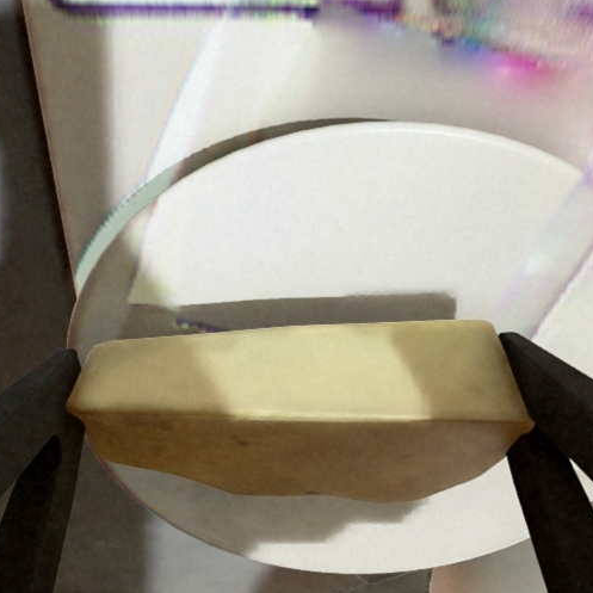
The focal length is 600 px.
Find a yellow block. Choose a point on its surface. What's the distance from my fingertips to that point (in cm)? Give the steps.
Where the fingertips would meet: at (287, 366), depth ≈ 11.0 cm
Yellow block: at (238, 425), depth ≈ 10.1 cm
Ahead = object depth - fingertip depth = 10.1 - 11.0 = -0.9 cm
Right of the fingertips ≈ -0.9 cm
Down from the fingertips ≈ 0.7 cm
Total distance = √(ahead² + right² + down²) = √((-0.9)² + (-0.9)² + 0.7²) = 1.5 cm
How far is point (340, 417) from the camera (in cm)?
9.6
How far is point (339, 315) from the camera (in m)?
0.128
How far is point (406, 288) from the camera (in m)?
0.124
